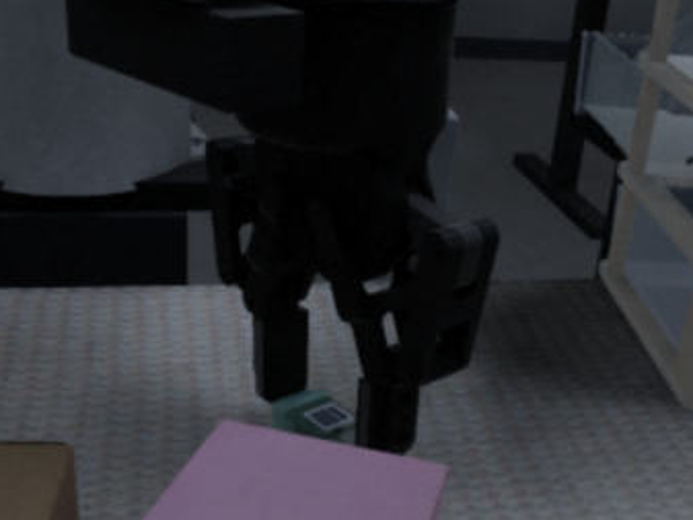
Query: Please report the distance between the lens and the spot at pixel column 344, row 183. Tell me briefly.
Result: 0.358 m from the camera.
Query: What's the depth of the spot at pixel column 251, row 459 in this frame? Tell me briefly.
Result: About 0.298 m from the camera.
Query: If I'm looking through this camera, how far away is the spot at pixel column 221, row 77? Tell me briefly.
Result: Somewhere near 0.282 m.
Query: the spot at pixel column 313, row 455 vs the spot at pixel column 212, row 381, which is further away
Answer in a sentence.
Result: The spot at pixel column 212, row 381 is farther.
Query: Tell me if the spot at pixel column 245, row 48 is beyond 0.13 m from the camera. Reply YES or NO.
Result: YES
